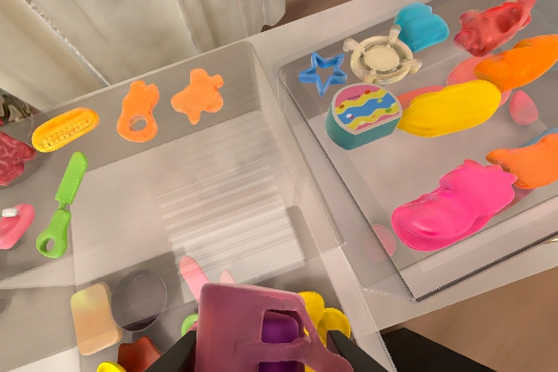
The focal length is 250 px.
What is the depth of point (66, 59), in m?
0.616
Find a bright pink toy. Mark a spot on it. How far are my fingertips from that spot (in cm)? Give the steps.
Where the fingertips would meet: at (261, 344), depth ≈ 8.6 cm
Bright pink toy: at (460, 218), depth ≈ 17.0 cm
Ahead = object depth − fingertip depth = 17.0 − 8.6 = 8.4 cm
Right of the fingertips ≈ 13.7 cm
Down from the fingertips ≈ -3.2 cm
Total distance = √(ahead² + right² + down²) = √(8.4² + 13.7² + (-3.2)²) = 16.4 cm
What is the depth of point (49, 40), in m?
0.572
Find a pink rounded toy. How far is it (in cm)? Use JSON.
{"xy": [24, 214], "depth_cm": 21.9}
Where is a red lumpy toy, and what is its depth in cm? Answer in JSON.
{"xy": [485, 40], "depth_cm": 22.1}
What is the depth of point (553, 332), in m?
0.774
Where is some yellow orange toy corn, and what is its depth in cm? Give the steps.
Location: (50, 134)
Edges: (33, 144), (95, 113)
Apparent size = √((95 − 33)² + (144 − 113)²) = 69 px
Physical size ≈ 6.7 cm
Distance from the camera = focal length × physical size / apparent size = 250 × 6.7 / 69 = 24.3 cm
